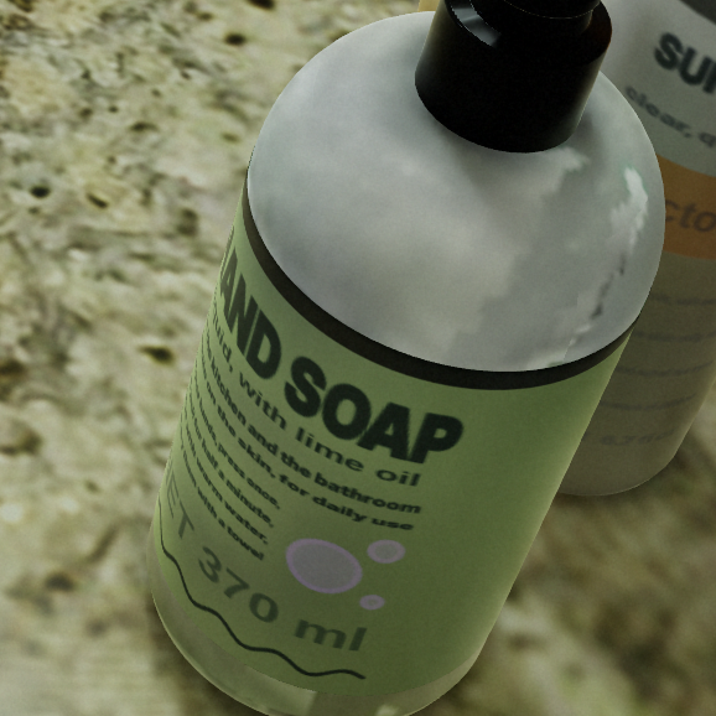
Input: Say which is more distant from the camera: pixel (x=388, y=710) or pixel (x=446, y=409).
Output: Of the pair pixel (x=388, y=710) and pixel (x=446, y=409), the one farther out is pixel (x=388, y=710).
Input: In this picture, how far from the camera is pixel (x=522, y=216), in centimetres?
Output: The z-distance from the camera to pixel (x=522, y=216) is 34 cm.
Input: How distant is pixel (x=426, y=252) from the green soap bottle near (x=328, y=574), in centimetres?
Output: Going straight from the green soap bottle near (x=328, y=574) to pixel (x=426, y=252) covers 7 cm.
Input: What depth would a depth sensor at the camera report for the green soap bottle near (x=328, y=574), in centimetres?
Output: The green soap bottle near (x=328, y=574) has a depth from the camera of 38 cm.
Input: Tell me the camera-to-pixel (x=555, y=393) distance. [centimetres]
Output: From where the picture was taken, pixel (x=555, y=393) is about 36 cm away.
